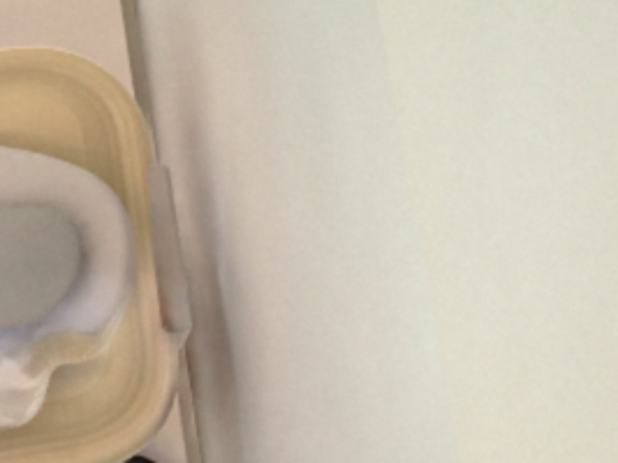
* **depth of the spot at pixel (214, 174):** 138 centimeters
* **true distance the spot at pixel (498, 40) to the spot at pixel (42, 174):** 53 centimeters
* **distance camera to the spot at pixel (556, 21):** 74 centimeters
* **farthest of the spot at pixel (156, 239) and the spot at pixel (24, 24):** The spot at pixel (24, 24)
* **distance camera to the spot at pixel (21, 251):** 124 centimeters
